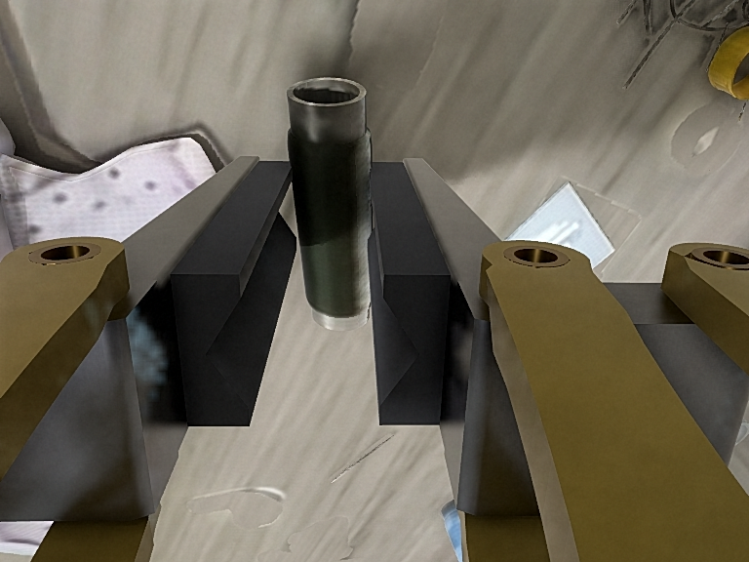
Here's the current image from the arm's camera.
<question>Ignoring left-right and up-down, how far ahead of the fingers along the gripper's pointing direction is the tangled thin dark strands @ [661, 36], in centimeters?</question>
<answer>Roughly 4.4cm.</answer>
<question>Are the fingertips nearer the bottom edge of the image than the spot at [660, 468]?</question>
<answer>No.</answer>
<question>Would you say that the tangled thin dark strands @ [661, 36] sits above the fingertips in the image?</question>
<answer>Yes.</answer>
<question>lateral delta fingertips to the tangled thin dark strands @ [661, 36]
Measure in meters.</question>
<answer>0.089m right.</answer>
